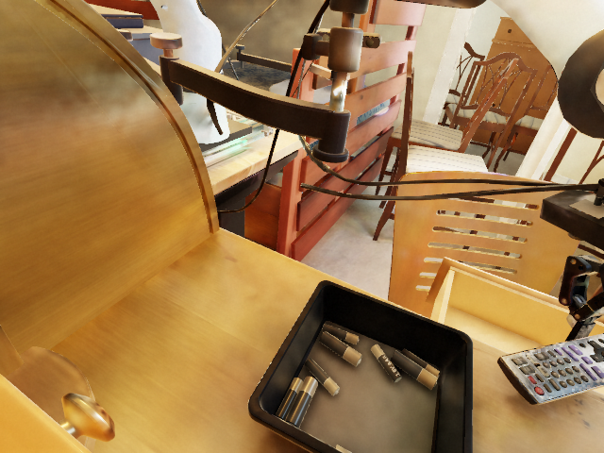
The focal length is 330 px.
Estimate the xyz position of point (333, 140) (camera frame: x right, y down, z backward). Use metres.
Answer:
(0.026, -0.070, -0.269)

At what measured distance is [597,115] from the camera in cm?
26.1

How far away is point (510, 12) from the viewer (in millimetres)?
366

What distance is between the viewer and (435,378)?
0.339 m

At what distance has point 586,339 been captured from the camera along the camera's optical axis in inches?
14.61

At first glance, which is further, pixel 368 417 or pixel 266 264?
pixel 266 264

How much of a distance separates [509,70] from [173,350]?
7.236 ft

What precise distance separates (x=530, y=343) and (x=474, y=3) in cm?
60.7

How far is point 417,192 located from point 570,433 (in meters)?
0.509

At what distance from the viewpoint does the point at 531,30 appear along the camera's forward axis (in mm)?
361

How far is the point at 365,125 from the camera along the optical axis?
1.831 metres

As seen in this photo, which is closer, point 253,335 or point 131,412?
point 131,412

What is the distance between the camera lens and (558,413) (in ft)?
1.113

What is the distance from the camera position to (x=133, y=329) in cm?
36.8

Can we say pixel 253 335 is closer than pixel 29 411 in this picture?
No

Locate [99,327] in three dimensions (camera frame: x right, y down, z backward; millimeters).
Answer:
(-225, 112, -367)

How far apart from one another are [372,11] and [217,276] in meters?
1.391
